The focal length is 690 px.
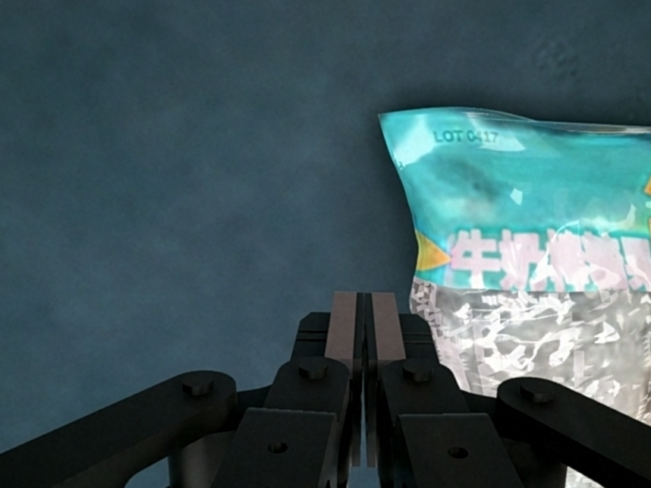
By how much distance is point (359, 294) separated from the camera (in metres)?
0.152

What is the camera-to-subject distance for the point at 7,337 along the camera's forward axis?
0.300m

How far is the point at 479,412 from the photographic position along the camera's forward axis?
4.41 inches

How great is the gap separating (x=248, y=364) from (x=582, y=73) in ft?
0.631

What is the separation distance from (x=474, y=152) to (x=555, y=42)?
59 millimetres

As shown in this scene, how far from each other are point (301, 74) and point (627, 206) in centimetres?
13.8

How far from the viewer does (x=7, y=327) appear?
298 millimetres

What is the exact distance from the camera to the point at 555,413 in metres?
0.102

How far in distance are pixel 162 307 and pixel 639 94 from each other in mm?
225

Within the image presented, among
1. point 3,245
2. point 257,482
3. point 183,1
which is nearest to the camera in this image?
point 257,482

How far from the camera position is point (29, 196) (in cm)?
28.0

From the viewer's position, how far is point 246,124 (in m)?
0.280

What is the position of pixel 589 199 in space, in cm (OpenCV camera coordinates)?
(10.3, -1.7, 27.0)

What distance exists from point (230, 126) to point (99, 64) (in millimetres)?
55

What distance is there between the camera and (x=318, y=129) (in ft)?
0.931

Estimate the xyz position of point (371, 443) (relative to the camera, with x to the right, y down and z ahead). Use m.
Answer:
(0.008, 0.037, 0.126)

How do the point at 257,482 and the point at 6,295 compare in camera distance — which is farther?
the point at 6,295

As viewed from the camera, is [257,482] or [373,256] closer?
[257,482]

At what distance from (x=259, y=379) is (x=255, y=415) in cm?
23.2

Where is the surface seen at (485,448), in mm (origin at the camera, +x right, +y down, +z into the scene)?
(20, 25, 85)

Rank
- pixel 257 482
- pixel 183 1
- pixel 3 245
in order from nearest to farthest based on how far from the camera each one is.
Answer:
pixel 257 482, pixel 183 1, pixel 3 245

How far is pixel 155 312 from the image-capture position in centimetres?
30.3

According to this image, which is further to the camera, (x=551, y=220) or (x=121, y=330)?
(x=121, y=330)
